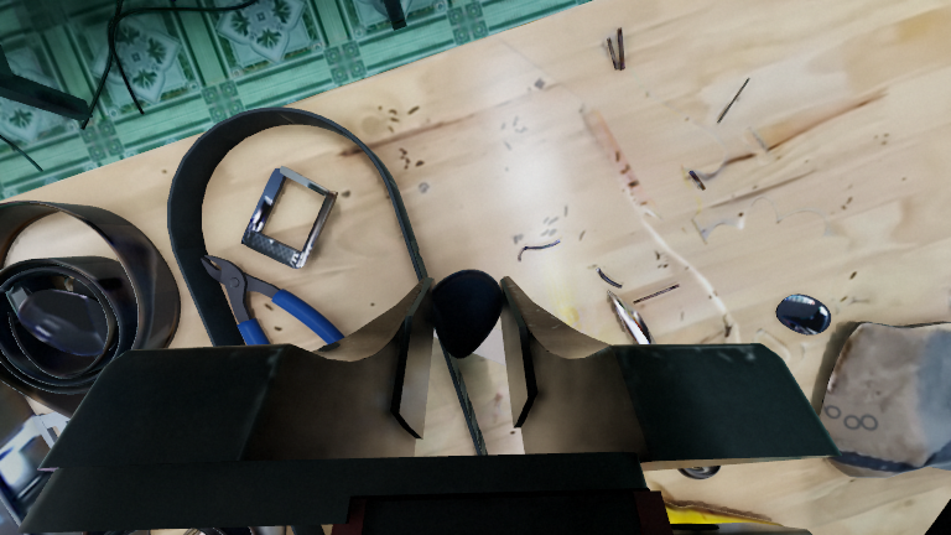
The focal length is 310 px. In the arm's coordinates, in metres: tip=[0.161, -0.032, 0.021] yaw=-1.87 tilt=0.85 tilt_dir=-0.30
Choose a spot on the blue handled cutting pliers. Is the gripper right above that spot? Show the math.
Blue handled cutting pliers: pixel (233, 273)
Where the gripper would land: (465, 260)
Offset right in the picture: about -0.155 m
Offset up in the picture: about -0.006 m
Picture right, in the arm's axes = (cos(yaw), sin(yaw)) = (cos(-1.87), sin(-1.87)) = (-0.295, -0.956)
Picture up, in the arm's axes = (-sin(yaw), cos(yaw)) = (0.956, -0.295)
Move = offset right * picture right + offset up * picture up = -0.155 * (-0.295, -0.956) + (-0.006) * (0.956, -0.295) = (0.040, 0.150) m
New position = tip + move = (0.161, -0.032) + (0.040, 0.150) = (0.201, 0.118) m
Length of the move = sqrt(0.040^2 + 0.150^2) = 0.155 m
Lined up (within 0.02 m)? 0.155 >= 0.02, so no
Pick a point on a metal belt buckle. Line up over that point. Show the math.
Metal belt buckle: pixel (263, 211)
Where the gripper would land: (465, 260)
Offset right in the picture: about -0.134 m
Offset up in the picture: about 0.035 m
Picture right, in the arm's axes = (cos(yaw), sin(yaw)) = (cos(-1.87), sin(-1.87)) = (-0.295, -0.956)
Picture up, in the arm's axes = (-sin(yaw), cos(yaw)) = (0.956, -0.295)
Move = offset right * picture right + offset up * picture up = -0.134 * (-0.295, -0.956) + 0.035 * (0.956, -0.295) = (0.073, 0.118) m
New position = tip + move = (0.161, -0.032) + (0.073, 0.118) = (0.234, 0.086) m
Length of the move = sqrt(0.073^2 + 0.118^2) = 0.139 m
Lined up before the move (within 0.02 m)? 0.139 >= 0.02, so no
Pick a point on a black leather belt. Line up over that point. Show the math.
Black leather belt: pixel (206, 150)
Where the gripper would land: (465, 260)
Offset right in the picture: about -0.162 m
Offset up in the picture: about 0.073 m
Picture right, in the arm's axes = (cos(yaw), sin(yaw)) = (cos(-1.87), sin(-1.87)) = (-0.295, -0.956)
Picture up, in the arm's axes = (-sin(yaw), cos(yaw)) = (0.956, -0.295)
Move = offset right * picture right + offset up * picture up = -0.162 * (-0.295, -0.956) + 0.073 * (0.956, -0.295) = (0.118, 0.133) m
New position = tip + move = (0.161, -0.032) + (0.118, 0.133) = (0.279, 0.101) m
Length of the move = sqrt(0.118^2 + 0.133^2) = 0.178 m
Lined up before the move (within 0.02 m)? 0.178 >= 0.02, so no
